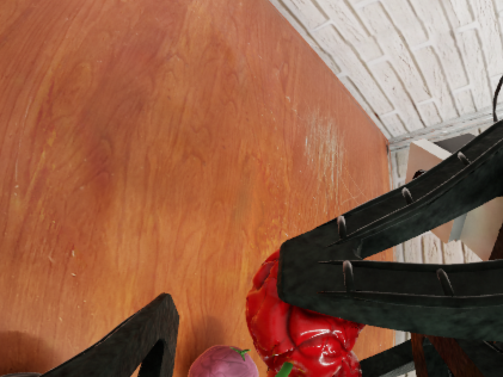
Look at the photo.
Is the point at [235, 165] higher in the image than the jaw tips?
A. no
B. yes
B
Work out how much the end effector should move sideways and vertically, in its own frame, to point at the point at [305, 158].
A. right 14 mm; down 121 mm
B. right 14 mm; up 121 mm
A
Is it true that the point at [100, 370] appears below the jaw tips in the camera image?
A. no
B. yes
B
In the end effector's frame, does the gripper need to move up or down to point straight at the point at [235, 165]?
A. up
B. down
B
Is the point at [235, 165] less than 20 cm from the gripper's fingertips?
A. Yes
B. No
B
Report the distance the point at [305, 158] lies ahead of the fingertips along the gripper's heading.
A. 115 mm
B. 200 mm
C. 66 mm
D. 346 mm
D
